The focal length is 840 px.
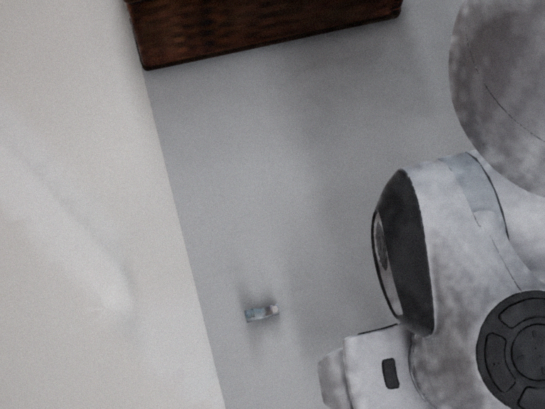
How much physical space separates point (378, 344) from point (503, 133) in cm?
32.3

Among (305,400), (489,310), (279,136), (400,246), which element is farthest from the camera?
(279,136)

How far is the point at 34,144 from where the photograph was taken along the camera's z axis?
83.4 cm

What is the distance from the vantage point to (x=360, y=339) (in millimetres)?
618

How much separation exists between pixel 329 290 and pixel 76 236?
0.25m

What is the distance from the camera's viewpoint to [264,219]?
81.9 cm

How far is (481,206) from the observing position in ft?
1.70

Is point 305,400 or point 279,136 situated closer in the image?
point 305,400

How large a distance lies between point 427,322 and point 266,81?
0.39 metres

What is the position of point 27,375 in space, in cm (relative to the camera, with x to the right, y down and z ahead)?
(-22.9, 16.0, 78.8)

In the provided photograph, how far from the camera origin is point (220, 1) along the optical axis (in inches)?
29.34

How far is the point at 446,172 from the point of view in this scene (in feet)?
1.75

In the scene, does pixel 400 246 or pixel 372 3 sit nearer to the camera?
pixel 400 246

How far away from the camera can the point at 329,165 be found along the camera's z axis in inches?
32.73

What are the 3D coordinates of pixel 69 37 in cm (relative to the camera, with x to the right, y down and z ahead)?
(-20.6, -16.9, 85.8)

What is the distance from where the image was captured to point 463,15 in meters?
0.32

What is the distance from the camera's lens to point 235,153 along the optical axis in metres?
0.83

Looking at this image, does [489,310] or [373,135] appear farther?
[373,135]

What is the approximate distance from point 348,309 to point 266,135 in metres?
0.19

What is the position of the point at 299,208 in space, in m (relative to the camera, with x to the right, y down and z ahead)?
(0.027, 0.004, 0.822)

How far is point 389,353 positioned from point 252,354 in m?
0.21

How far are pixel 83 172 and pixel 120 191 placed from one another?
0.04 meters

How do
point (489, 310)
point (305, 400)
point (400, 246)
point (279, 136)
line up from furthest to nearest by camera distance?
1. point (279, 136)
2. point (305, 400)
3. point (400, 246)
4. point (489, 310)
